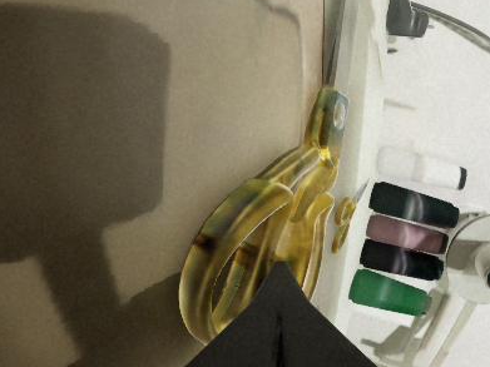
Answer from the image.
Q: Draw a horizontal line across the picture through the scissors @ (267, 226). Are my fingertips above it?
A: No.
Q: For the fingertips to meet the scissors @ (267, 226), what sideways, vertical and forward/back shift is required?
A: 0.5 centimetres to the left, 1.8 centimetres up and 0.6 centimetres forward.
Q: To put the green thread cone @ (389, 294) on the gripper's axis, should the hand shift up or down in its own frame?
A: Down.
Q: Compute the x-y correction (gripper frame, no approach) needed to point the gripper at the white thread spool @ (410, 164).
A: 15.7 centimetres to the right and 5.6 centimetres down.
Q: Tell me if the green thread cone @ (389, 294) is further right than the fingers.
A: Yes.
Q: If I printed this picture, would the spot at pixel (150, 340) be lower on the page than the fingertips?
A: Yes.
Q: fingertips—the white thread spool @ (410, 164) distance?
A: 29.4 centimetres.
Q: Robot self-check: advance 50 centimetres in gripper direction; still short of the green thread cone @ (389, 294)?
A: No.
